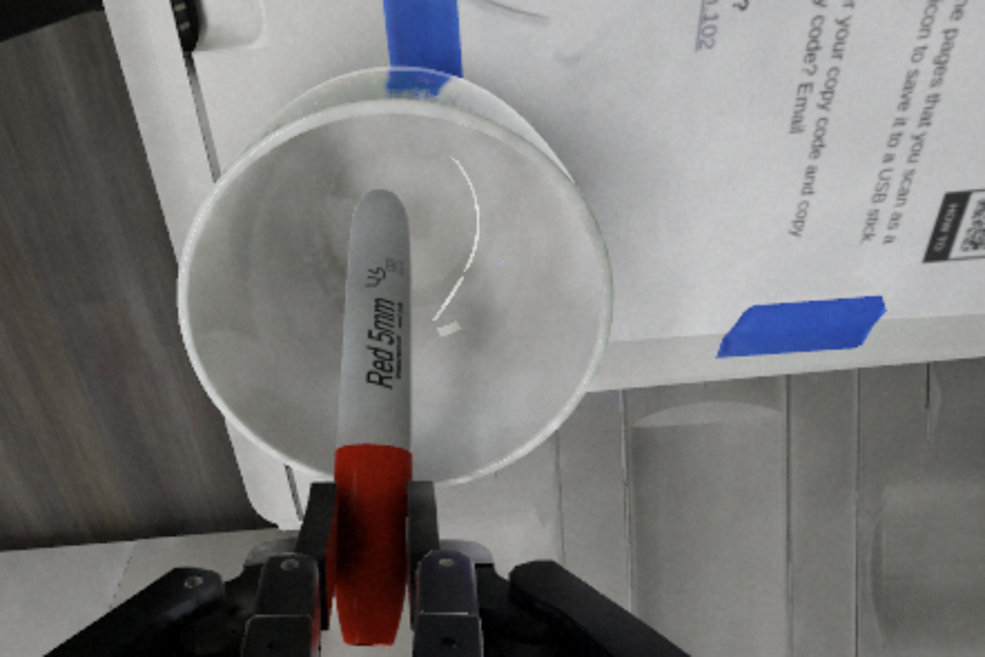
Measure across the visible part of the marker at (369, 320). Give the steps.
Real size ≈ 2.1 cm
Opposite edges: (343, 320), (412, 320)
Apparent size = 412 - 343 = 69 px
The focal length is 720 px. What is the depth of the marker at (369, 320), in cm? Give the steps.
Distance = focal length × real size / apparent size = 720 × 2.1 / 69 = 21.9 cm
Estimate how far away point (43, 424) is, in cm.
155.1
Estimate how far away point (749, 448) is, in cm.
41.9
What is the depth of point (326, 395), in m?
0.260
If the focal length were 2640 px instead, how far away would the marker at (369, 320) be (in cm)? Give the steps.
Distance = focal length × real size / apparent size = 2640 × 2.1 / 69 = 80.3 cm
